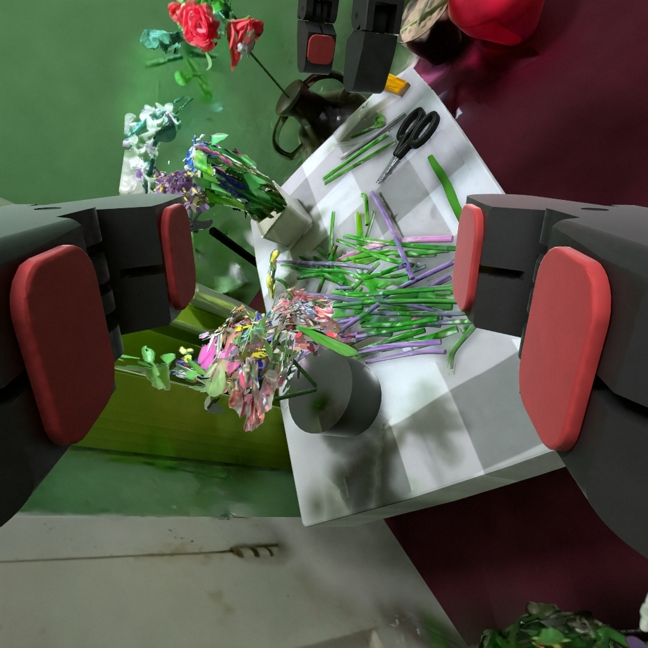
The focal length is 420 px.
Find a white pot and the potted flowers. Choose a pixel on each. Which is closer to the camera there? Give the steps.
White pot: at (278, 216), depth ≈ 68.8 cm
Potted flowers: at (319, 385), depth ≈ 47.5 cm
Compare the depths: 47.5 < 68.8
Closer: potted flowers
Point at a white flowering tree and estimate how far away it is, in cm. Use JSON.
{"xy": [168, 122], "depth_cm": 81.1}
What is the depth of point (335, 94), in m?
0.881
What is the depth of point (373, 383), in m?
0.484
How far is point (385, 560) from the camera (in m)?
0.626
